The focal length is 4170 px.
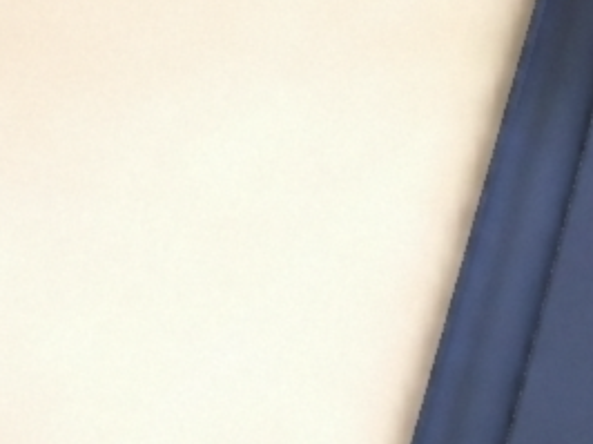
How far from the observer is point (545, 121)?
547 mm

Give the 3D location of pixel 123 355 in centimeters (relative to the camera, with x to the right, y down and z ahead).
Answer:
(-2.1, 1.6, 51.5)

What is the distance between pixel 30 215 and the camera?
527 mm

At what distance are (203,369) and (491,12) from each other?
76 mm

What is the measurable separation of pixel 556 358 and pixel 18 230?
69mm

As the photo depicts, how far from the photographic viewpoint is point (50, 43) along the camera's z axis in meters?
0.546

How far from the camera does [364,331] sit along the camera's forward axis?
1.722 feet

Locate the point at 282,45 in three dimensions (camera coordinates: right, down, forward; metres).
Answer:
(-0.002, -0.023, 0.553)

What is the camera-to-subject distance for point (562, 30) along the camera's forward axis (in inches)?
22.01

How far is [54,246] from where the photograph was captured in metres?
0.524

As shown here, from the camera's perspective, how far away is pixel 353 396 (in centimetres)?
51.8

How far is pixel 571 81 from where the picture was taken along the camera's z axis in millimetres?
552

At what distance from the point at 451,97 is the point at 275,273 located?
41 millimetres

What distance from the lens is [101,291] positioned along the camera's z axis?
52.1 centimetres

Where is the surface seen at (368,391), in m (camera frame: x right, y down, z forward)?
(0.009, 0.021, 0.519)
